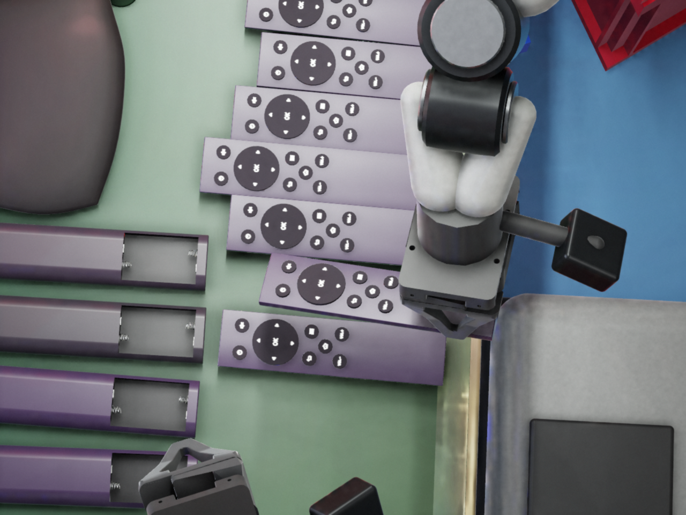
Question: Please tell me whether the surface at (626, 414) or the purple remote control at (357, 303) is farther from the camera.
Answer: The surface at (626, 414).

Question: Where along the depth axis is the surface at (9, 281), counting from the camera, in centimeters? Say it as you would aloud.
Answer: One hundred sixty-six centimetres.

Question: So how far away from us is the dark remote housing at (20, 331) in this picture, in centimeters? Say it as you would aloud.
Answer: One hundred sixty-three centimetres.

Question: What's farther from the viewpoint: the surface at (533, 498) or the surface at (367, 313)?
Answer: The surface at (533, 498).

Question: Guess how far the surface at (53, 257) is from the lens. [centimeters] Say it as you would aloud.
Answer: One hundred sixty-five centimetres.

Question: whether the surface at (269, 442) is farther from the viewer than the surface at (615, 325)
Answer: No.

